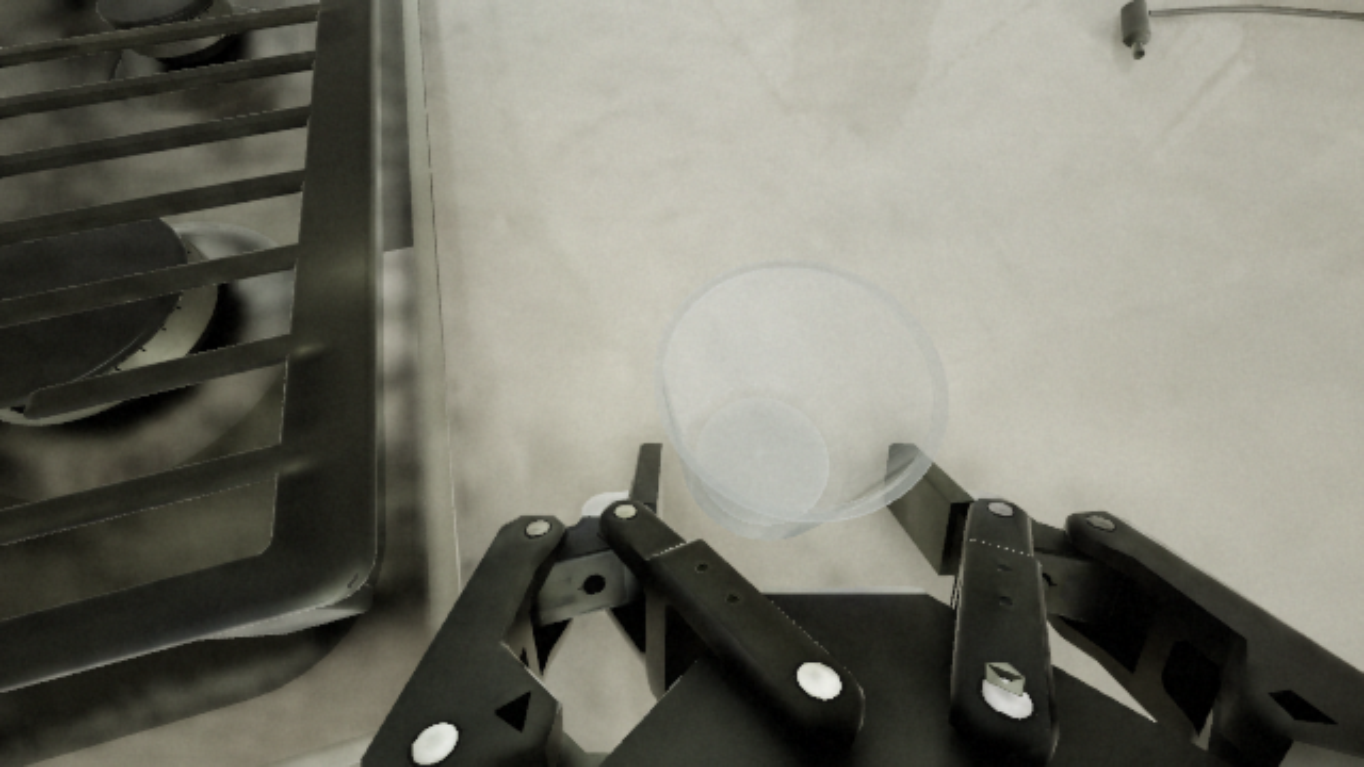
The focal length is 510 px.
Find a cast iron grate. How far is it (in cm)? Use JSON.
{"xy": [333, 537], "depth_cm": 12.2}
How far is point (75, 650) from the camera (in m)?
0.111
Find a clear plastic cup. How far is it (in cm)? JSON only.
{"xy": [770, 461], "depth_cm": 17.7}
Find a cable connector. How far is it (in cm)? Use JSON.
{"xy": [1139, 18], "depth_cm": 28.1}
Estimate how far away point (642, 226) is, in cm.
22.6
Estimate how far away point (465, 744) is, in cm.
6.5
